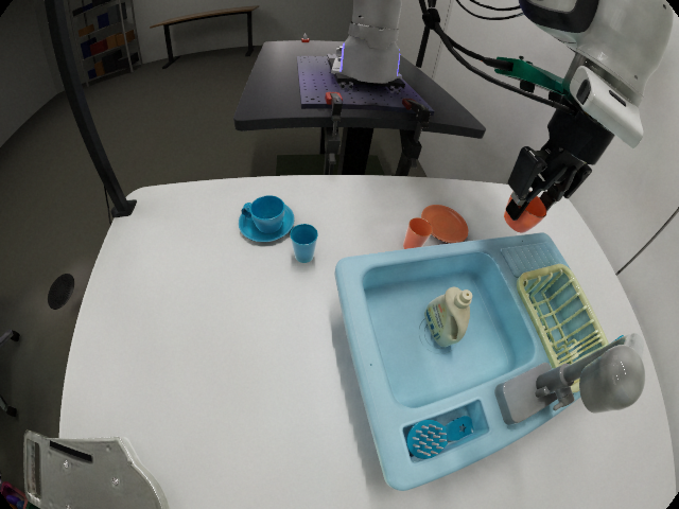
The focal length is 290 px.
How much distance separates the camera from the yellow green dish rack located at column 533, row 315, in cm?
30.3

How much distance separates the camera from the detergent bottle located at column 449, row 330, in cm?
31.1

How much distance separates the camera from the grey toy faucet located at column 614, row 380, in cm?
7.7

How much distance separates the camera from the blue brush located at column 421, row 435, in cm?
22.0

How much distance separates the camera from the orange cup located at column 524, row 223, in cm?
32.2

